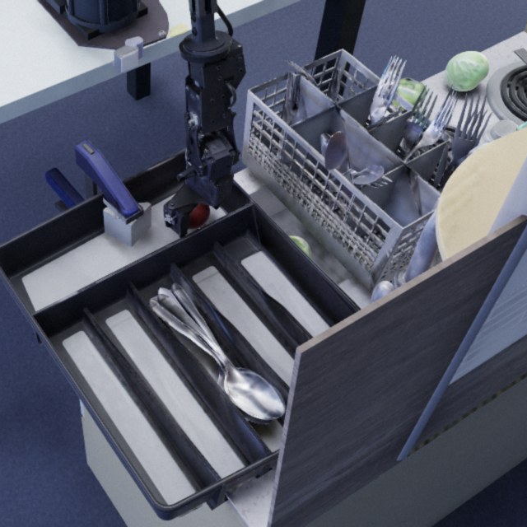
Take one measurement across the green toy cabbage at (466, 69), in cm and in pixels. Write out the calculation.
Actual size: about 4.9 cm
Edges: (453, 56), (479, 83)
Size in the image = sqrt((479 - 453)^2 + (83 - 56)^2) = 37 px
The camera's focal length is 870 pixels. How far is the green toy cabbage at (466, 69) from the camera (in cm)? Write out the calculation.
Depth = focal length * actual size / size in the image = 870 * 4.9 / 37 = 115.2 cm
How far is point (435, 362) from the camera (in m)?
0.69
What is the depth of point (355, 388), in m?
0.62
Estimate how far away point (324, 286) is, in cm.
94.9
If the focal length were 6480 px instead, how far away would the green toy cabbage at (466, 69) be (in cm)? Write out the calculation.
Depth = focal length * actual size / size in the image = 6480 * 4.9 / 37 = 858.2 cm
